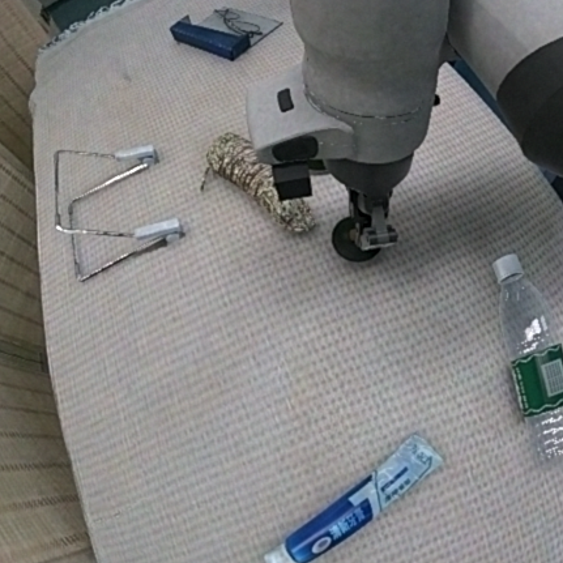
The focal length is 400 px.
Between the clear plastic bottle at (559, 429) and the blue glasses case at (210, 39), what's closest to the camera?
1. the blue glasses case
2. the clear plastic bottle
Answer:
2
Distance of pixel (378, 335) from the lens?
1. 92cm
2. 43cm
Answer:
2
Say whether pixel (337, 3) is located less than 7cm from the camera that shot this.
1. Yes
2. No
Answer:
2
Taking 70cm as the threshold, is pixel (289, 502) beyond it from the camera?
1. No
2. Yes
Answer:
1
